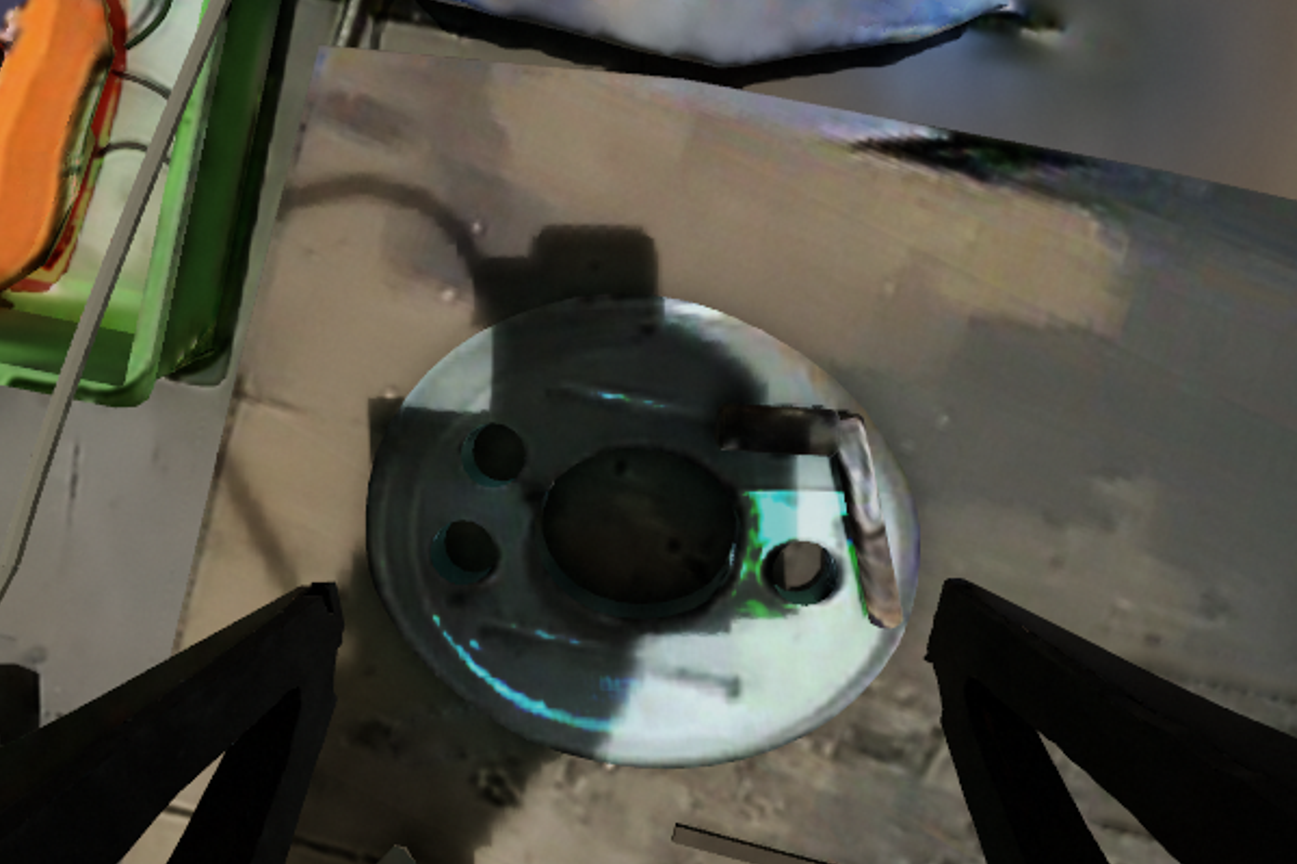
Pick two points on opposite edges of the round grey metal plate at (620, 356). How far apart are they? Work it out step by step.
Actual span ≈ 19.2 cm
Edges: (412, 389), (874, 678)
Span in the image = sqrt((874 - 412)^2 + (678 - 389)^2) = 545 px
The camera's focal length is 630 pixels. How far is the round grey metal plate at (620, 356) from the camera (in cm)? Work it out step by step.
Depth = focal length * actual span / span in the image = 630 * 19.2 / 545 = 22.2 cm
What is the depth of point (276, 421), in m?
0.24
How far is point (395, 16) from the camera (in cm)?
49.4
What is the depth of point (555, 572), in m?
0.23
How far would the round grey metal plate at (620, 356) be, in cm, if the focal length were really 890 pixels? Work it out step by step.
Depth = focal length * actual span / span in the image = 890 * 19.2 / 545 = 31.4 cm
